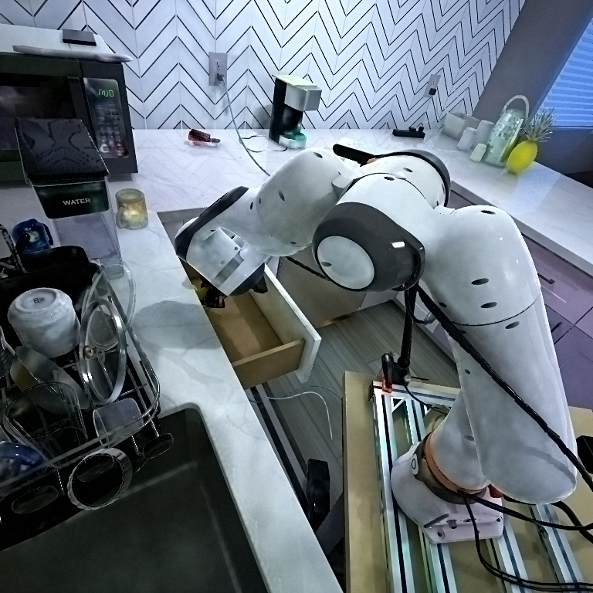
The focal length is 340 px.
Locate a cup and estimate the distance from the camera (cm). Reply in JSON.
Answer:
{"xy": [52, 318], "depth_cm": 51.2}

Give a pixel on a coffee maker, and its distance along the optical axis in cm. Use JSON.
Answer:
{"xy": [286, 112], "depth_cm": 152.7}

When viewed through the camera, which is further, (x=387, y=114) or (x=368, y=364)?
(x=387, y=114)

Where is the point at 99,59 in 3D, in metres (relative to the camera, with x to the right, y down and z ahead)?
(-0.515, -0.620, 0.900)

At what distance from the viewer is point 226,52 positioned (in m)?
1.440

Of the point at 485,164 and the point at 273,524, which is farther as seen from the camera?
the point at 485,164

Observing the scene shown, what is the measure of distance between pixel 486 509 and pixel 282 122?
5.066 ft

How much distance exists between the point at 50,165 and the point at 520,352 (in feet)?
2.523

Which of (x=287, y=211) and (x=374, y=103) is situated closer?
(x=287, y=211)

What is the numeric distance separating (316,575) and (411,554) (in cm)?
30.3

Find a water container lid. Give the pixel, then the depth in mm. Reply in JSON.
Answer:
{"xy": [57, 149], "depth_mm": 653}

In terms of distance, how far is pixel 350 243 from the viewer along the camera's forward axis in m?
0.336

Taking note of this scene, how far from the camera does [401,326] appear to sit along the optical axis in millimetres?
2201

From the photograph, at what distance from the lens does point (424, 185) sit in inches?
14.86

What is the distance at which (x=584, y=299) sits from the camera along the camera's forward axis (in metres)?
1.330

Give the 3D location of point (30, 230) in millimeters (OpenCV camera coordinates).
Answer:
(-489, -121, 632)

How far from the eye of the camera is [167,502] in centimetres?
68.9

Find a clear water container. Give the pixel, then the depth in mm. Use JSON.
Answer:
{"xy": [99, 232], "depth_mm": 696}

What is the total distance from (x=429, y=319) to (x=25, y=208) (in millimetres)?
1061

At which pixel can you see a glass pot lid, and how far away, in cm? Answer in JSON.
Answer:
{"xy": [107, 381], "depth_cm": 49.1}

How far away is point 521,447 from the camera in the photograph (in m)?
0.386

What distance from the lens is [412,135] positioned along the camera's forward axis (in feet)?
6.787

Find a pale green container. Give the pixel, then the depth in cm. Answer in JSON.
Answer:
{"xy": [511, 118], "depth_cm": 180.3}
